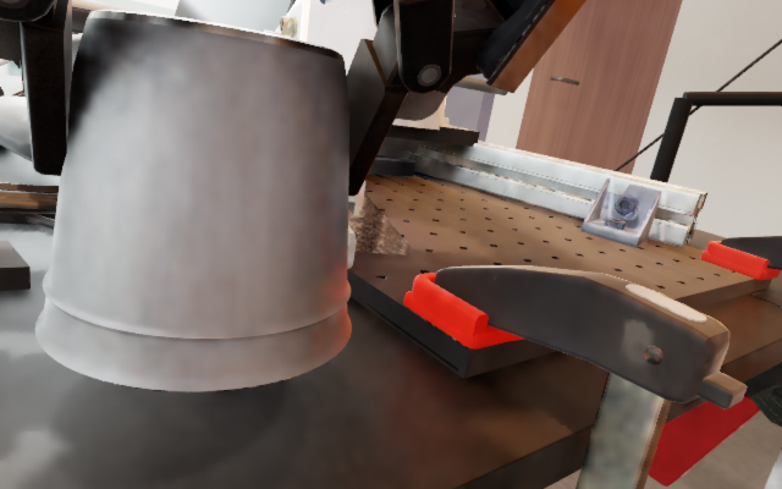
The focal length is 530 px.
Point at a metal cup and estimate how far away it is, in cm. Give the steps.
Pixel: (248, 186)
Edges: (184, 392), (237, 27)
Apparent size = √((237 - 184)² + (392 - 27)²) = 369 px
Actual size ≈ 7.3 cm
Distance = focal length · actual size / apparent size = 530 · 7.3 / 369 = 10.5 cm
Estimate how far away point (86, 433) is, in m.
0.125
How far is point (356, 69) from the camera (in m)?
0.136
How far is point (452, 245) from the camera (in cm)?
29.6
